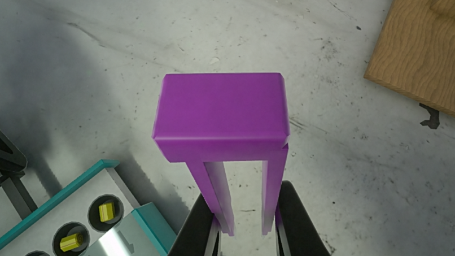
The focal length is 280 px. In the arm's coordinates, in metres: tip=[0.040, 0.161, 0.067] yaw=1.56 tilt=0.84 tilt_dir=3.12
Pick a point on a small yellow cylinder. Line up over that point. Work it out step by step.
Small yellow cylinder: pixel (69, 243)
Going straight down, the gripper lands at: (246, 177)
Offset right in the image ~ -0.140 m
Offset up in the image ~ -0.045 m
Image right, in the arm's axes = (cos(yaw), sin(yaw)) = (cos(1.56), sin(1.56)) = (0.011, 1.000)
Image up, in the arm's axes = (-sin(yaw), cos(yaw)) = (-1.000, 0.011)
Move = offset right * image right + offset up * image up = -0.140 * (0.011, 1.000) + (-0.045) * (-1.000, 0.011) = (0.043, -0.140) m
New position = tip + move = (0.040, 0.161) + (0.043, -0.140) = (0.083, 0.021) m
Length of the move = sqrt(0.043**2 + (-0.140)**2) = 0.146 m
Lined up before the move (within 0.02 m)? 0.146 >= 0.02, so no
